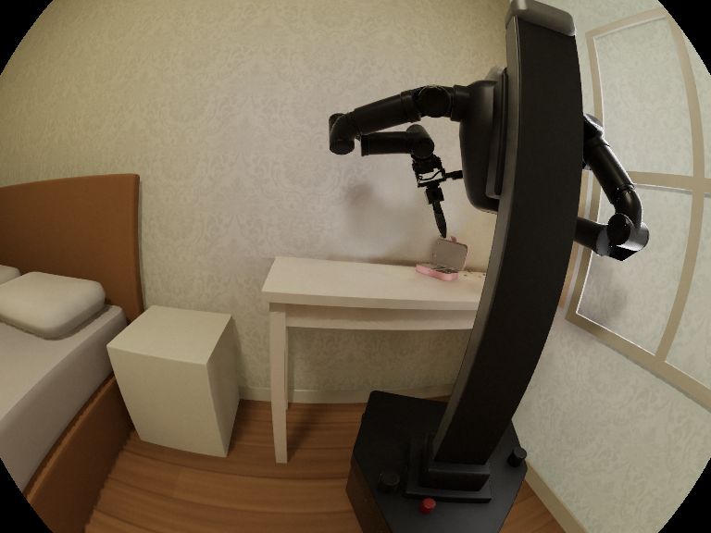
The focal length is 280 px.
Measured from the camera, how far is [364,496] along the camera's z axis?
60.9 centimetres

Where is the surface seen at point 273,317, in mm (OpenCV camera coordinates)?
(-222, 139, 722)

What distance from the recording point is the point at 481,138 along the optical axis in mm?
552

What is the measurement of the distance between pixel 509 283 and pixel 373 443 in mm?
633

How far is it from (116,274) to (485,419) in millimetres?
1401

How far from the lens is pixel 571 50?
0.319m

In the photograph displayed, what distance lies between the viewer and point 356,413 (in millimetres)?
1245

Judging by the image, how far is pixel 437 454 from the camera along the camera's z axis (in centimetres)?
56.0

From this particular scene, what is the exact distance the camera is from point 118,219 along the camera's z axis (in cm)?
83.3

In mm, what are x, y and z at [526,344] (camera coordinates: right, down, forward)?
(339, 155, 465)

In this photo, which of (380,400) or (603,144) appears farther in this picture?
(380,400)

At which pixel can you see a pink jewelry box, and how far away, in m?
[452, 263], 1.099 m

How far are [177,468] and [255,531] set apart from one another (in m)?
0.392

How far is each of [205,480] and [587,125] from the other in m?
1.648

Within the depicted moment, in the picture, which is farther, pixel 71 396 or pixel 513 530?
pixel 513 530

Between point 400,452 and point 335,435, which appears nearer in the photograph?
point 400,452

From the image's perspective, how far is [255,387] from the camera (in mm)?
1209

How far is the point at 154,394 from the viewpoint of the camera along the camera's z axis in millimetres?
713
